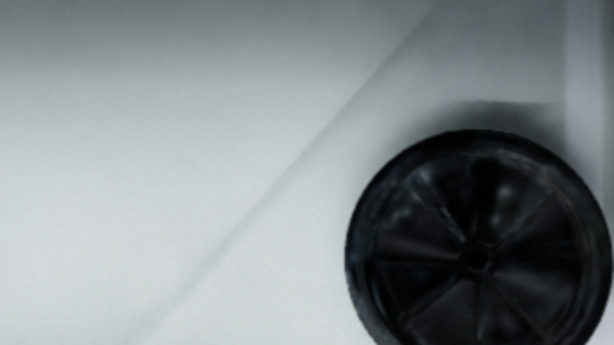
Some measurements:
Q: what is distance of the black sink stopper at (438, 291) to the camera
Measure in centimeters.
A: Roughly 30.4 centimeters.
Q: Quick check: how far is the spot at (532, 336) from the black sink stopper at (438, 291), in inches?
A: I get 1.5 inches.
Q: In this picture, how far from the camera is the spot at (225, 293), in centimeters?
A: Estimated at 34.3 centimeters.
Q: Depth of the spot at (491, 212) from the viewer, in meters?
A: The depth is 0.294 meters.
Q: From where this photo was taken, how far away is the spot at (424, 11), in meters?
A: About 0.315 meters.
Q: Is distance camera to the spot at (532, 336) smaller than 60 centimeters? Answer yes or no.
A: Yes
